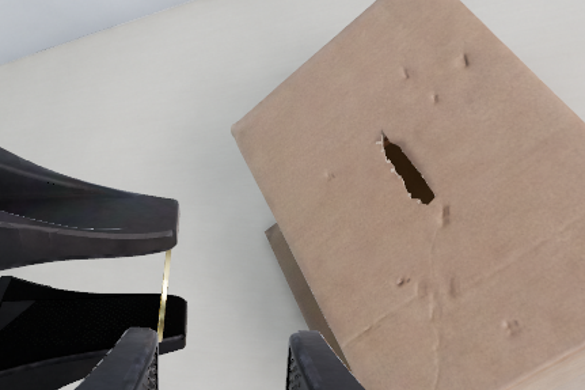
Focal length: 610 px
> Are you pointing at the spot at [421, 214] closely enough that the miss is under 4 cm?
no
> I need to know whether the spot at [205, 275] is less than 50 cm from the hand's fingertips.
yes
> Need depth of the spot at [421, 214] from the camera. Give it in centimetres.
27.0 cm or so.
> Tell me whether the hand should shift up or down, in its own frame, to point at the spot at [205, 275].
It's down in the gripper's frame.
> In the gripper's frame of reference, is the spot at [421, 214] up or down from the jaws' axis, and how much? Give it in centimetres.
Move 2.2 cm down.
